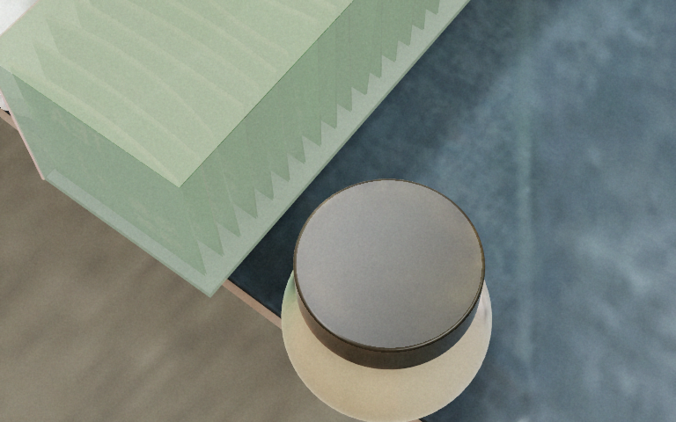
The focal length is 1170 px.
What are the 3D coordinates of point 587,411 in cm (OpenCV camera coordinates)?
(9.9, 8.0, 46.4)

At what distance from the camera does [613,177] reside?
514mm

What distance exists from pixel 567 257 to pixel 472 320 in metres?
0.096

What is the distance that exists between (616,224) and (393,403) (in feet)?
0.464

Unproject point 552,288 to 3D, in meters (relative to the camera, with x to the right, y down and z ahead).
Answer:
(0.090, 0.033, 0.489)

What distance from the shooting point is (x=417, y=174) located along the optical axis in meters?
0.516

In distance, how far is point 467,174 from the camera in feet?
1.691

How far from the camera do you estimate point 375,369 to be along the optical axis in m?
0.415

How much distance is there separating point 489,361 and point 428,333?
8.6cm

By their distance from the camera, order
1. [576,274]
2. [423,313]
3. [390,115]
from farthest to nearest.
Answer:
[390,115]
[576,274]
[423,313]

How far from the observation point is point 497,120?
528mm

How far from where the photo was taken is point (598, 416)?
0.463m

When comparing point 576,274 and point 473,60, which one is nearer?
point 576,274

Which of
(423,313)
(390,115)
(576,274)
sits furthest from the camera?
(390,115)

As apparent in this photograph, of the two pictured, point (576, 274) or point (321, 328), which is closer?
point (321, 328)

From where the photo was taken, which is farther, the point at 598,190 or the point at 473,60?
the point at 473,60

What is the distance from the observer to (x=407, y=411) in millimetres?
431

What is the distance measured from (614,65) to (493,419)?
182 mm

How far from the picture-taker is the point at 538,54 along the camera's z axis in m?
0.545

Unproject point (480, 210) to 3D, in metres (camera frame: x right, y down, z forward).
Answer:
(0.062, 0.000, 0.507)

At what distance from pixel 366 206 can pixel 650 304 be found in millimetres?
142

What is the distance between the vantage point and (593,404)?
0.465m

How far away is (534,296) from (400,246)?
99 millimetres
